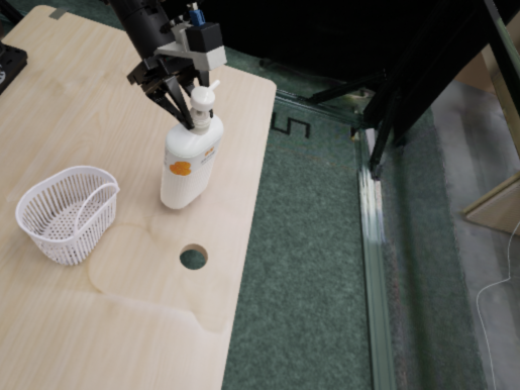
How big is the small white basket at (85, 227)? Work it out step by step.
True size ≈ 14.2 cm
Edge pixels: (36, 244), (108, 172)
Apparent size = √((108 − 36)² + (244 − 172)²) = 102 px
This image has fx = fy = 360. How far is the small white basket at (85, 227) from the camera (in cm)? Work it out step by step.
Depth = focal length × true size ÷ apparent size = 360 × 14.2 ÷ 102 = 50.1 cm
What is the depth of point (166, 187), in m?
0.597
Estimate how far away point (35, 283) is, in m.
0.540
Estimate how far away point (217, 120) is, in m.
0.549
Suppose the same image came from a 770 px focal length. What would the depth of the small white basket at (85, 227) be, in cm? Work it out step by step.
Depth = focal length × true size ÷ apparent size = 770 × 14.2 ÷ 102 = 107.2 cm
